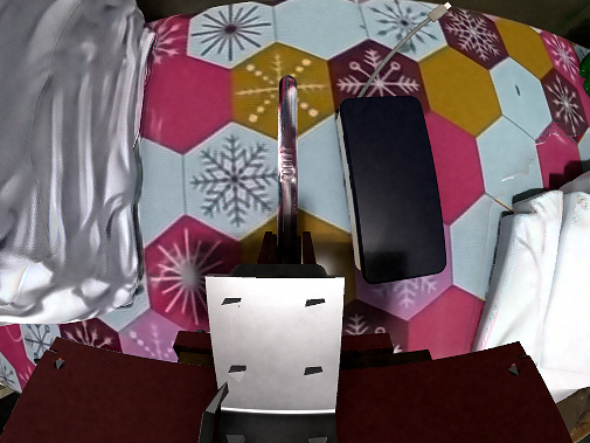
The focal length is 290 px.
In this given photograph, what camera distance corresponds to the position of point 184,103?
0.26 m

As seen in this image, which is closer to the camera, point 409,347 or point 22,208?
point 22,208

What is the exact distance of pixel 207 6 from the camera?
29.1 cm

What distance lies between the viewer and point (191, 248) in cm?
25.1

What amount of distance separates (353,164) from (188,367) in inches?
7.05

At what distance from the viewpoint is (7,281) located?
10.5 cm

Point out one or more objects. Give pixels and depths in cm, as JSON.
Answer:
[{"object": "smartphone", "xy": [416, 249], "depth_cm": 20.5}, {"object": "grey charging cable", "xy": [432, 18], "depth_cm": 16.6}]

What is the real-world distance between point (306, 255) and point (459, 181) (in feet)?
0.65

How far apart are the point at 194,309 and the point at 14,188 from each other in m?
0.18

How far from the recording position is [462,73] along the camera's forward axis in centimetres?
25.1

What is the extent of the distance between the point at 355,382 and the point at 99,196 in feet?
0.74

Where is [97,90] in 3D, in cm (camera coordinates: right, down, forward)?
(-17.2, -11.4, 19.1)

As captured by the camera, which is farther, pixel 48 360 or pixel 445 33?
pixel 445 33

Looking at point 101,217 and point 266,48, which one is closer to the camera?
point 101,217

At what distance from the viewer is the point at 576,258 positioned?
0.18 meters

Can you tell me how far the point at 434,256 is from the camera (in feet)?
0.67

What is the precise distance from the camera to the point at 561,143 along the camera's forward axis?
9.55 inches

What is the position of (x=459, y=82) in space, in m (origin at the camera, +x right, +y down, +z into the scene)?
(0.178, -0.150, 0.250)
